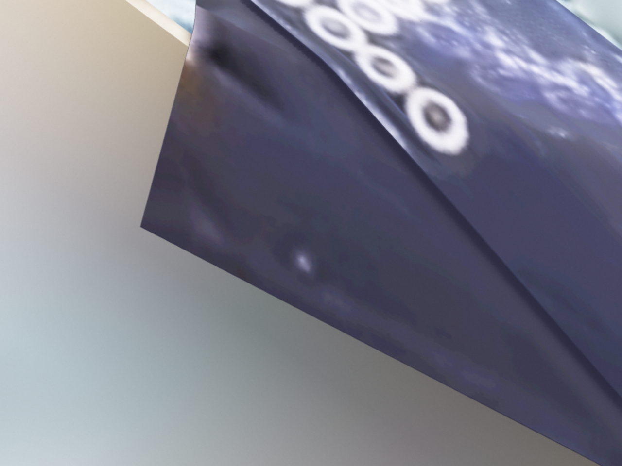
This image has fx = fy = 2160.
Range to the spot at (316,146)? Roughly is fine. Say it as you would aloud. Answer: Twenty-one inches.
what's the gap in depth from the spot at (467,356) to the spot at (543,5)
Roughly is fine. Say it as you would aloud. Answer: Four inches.
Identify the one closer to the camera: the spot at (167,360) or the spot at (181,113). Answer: The spot at (181,113).
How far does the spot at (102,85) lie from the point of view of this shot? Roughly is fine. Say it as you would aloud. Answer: Twenty-one inches.
